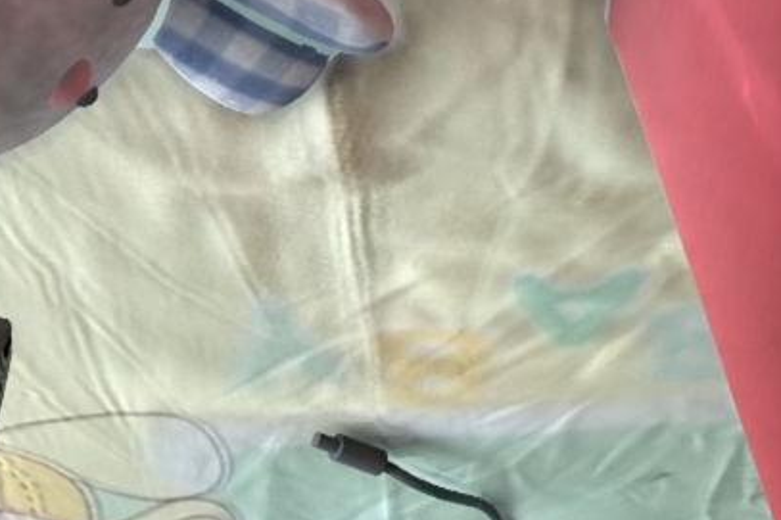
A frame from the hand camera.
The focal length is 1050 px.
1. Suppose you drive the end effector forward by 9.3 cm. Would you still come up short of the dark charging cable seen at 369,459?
Yes
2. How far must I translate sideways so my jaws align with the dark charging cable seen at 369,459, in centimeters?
5.0 to the right
